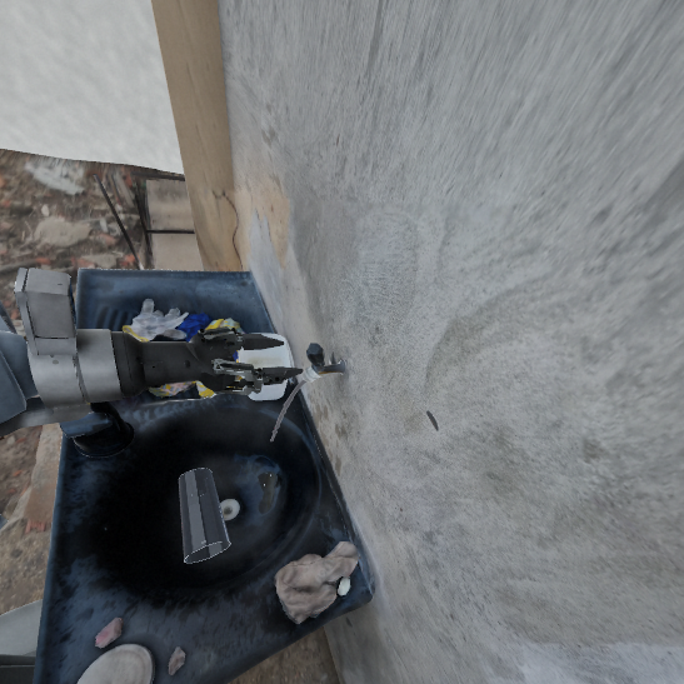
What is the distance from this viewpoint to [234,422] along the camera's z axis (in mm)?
796

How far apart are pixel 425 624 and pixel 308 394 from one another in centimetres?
53.8

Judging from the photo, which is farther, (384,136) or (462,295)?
(384,136)

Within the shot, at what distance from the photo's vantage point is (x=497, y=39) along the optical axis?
0.21 m

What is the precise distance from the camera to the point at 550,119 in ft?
0.59

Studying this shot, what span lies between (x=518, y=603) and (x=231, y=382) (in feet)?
1.26

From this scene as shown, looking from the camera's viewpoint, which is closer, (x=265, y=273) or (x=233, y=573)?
(x=233, y=573)

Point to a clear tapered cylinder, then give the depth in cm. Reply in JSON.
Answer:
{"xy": [194, 503], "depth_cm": 65.1}

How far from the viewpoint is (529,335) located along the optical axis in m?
0.18

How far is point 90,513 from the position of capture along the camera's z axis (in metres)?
0.55

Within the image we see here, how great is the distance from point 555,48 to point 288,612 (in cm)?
74.2

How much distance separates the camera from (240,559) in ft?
2.03

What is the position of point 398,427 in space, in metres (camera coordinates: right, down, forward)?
(0.079, 0.121, 0.348)

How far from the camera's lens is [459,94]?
0.24m

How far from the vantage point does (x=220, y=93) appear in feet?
3.62

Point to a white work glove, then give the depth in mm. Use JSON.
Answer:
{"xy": [145, 325], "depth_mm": 1000}

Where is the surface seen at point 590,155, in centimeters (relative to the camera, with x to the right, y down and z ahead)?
(13.6, -9.5, 15.8)

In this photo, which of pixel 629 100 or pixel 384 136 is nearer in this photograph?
pixel 629 100

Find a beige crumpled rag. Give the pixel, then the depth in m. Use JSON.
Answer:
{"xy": [311, 574], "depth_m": 0.463}

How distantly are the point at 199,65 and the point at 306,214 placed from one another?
792 mm
